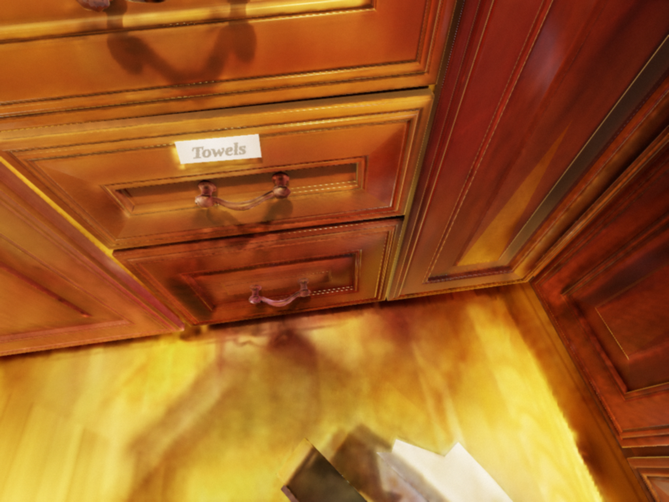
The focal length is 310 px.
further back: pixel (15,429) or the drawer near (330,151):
pixel (15,429)
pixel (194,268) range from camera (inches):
17.0
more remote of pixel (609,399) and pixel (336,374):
pixel (336,374)
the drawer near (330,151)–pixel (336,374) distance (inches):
19.6
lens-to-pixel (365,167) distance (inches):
12.7
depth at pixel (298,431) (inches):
23.5
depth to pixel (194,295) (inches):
19.3
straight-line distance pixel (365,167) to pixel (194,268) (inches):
10.7
